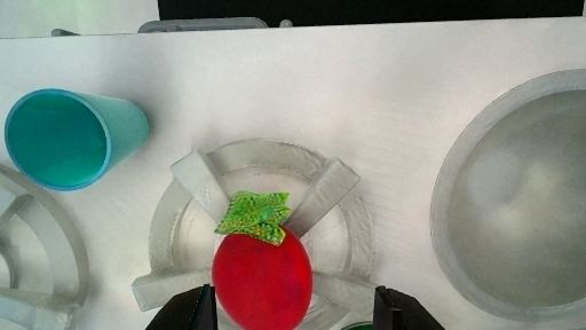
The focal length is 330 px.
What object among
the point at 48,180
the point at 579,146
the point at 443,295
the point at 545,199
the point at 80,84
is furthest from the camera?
the point at 545,199

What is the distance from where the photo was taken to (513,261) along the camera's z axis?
25.1 centimetres

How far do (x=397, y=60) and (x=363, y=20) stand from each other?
520 millimetres

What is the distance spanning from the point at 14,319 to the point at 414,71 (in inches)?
9.98

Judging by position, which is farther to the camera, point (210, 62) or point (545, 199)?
point (545, 199)

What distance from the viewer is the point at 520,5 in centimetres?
65.3

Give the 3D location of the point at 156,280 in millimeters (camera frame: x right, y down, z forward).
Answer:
(-72, 61, 176)

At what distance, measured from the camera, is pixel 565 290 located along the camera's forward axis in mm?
229

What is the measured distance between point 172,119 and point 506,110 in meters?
0.188

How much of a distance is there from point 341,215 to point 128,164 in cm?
12.6

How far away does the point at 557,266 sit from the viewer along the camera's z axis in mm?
242

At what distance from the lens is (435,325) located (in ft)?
0.299

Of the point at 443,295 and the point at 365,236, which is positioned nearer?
the point at 365,236

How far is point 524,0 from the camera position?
65.2 cm

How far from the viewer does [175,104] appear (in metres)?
0.181

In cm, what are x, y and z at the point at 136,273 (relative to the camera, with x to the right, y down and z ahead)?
(-9.5, 6.5, 20.1)

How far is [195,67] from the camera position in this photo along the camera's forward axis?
17.7 centimetres

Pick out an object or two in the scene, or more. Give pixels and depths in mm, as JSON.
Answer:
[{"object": "teal cup", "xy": [66, 146], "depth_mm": 157}, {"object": "red vegetable", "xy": [250, 250], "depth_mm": 145}]
